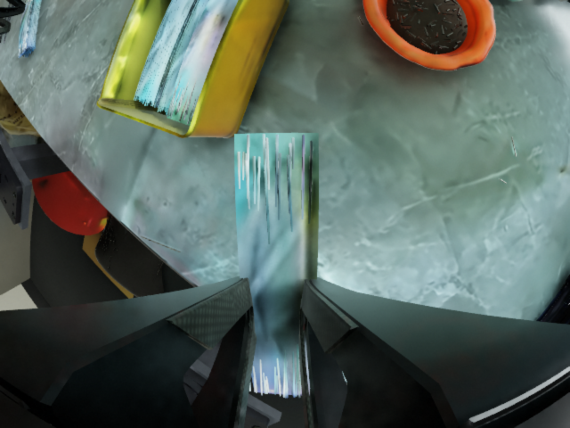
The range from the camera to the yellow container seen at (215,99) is 12.5 cm.
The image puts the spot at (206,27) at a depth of 11.4 cm.
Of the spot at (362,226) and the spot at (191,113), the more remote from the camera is the spot at (362,226).
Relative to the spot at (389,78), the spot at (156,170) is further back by 5.0 cm.
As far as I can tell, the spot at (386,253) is 17.6 cm from the camera.
